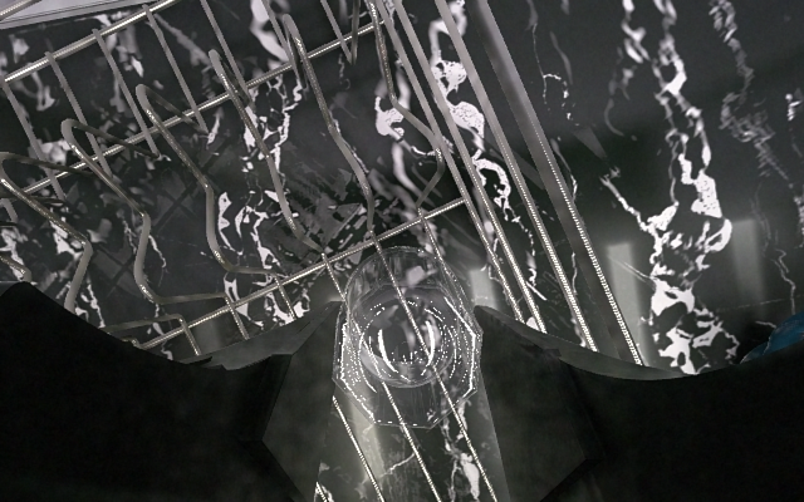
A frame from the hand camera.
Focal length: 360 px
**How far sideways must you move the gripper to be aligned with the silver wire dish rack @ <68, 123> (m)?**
0.125 metres to the left, more or less.

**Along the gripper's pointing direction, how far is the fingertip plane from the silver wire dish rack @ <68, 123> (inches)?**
1.9 inches more.

